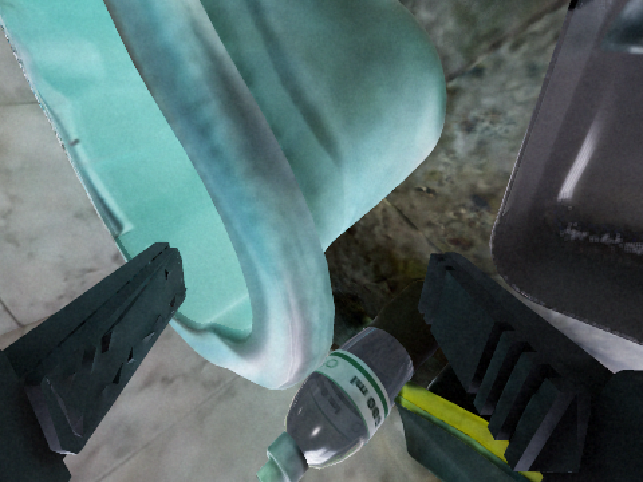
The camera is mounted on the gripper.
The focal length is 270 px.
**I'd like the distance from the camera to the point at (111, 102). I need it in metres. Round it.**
0.33

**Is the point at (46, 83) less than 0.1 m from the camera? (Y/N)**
N

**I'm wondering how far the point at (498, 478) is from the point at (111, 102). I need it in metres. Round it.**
0.52

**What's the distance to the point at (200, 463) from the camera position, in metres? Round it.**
0.27

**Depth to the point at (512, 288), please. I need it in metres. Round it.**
0.26

